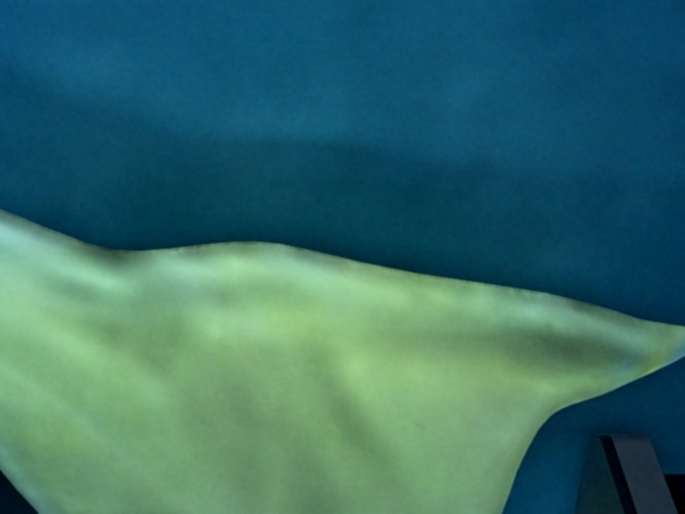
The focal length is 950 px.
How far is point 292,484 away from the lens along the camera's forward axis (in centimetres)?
10.5

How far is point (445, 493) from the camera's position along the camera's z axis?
104 mm

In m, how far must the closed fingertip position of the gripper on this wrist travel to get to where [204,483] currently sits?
0.037

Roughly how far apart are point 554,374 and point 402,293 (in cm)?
1.9

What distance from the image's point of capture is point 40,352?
0.334 ft

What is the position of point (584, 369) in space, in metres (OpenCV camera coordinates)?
(0.027, 0.012, 0.105)

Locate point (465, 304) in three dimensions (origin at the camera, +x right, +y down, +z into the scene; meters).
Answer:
(0.013, 0.005, 0.104)

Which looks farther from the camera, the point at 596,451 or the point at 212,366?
the point at 596,451

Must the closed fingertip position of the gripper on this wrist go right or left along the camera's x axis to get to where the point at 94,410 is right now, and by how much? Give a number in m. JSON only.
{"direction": "left", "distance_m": 0.022}

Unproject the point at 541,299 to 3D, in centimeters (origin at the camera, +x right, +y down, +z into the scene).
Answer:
(2.2, 0.5, 10.3)

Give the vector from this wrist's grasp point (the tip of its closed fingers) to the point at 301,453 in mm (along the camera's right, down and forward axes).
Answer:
(0, -8, -35)

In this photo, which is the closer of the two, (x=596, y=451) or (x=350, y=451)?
(x=350, y=451)

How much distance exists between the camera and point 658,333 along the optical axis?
0.342ft

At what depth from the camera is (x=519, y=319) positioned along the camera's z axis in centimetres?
10.4

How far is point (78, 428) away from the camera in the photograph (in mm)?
104

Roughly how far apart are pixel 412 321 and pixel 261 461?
0.023 meters

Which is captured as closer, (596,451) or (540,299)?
(540,299)

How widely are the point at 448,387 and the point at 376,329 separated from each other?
0.034 feet

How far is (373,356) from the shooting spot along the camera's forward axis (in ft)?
0.342

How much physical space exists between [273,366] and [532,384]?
0.094ft

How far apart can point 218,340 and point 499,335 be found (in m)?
0.031

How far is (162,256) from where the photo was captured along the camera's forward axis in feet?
0.328

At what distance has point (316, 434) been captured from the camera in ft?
0.343
